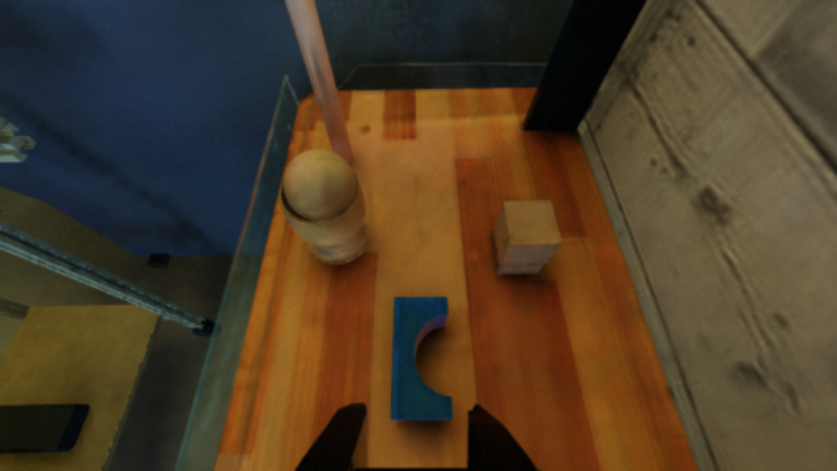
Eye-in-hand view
- distance from camera to the wooden egg cup?
1. 95 mm
2. 743 mm
3. 374 mm
4. 189 mm
- 4
- I'm about to grab the wooden egg located at 305,179. How wide is it?
1. 37 mm
2. 245 mm
3. 130 mm
4. 69 mm
- 1
- Looking at the beige block located at 538,234, how wide is it?
1. 17 mm
2. 38 mm
- 2
- So which is further, the wooden egg located at 305,179 or the white cylindrical rod?
1. the white cylindrical rod
2. the wooden egg
- 1
